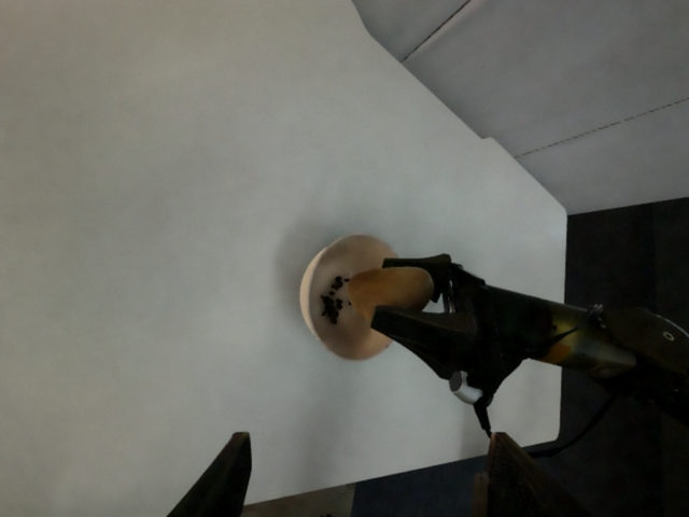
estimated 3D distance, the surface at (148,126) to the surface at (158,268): 0.14 m.
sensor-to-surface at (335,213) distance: 0.38 m.
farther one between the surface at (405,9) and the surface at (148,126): The surface at (405,9).
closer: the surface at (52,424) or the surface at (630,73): The surface at (52,424).
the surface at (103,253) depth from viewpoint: 0.24 m.
